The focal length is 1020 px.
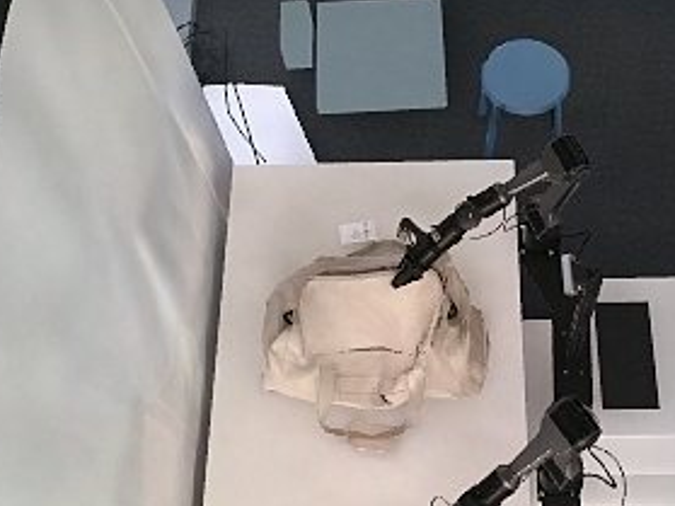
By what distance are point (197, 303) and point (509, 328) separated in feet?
2.485

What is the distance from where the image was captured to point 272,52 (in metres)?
3.792

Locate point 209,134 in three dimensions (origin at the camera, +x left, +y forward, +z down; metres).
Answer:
(0.339, 2.755, -0.317)

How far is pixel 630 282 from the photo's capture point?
2.501 m

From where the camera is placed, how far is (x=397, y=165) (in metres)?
2.689

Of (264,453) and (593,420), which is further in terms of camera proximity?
(264,453)

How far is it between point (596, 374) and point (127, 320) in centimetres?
111.5

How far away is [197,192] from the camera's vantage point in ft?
8.296

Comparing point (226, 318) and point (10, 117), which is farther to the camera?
point (226, 318)

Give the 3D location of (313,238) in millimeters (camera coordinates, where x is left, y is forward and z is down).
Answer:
(60, 2631, -38)

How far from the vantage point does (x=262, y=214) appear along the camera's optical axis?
2.676m

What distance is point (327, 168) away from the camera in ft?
8.889

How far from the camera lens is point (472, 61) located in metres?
3.680

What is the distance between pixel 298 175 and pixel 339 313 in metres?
0.503

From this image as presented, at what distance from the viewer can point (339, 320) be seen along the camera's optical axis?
236.5 centimetres

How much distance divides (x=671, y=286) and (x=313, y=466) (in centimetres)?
97.4

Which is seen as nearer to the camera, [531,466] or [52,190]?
[52,190]
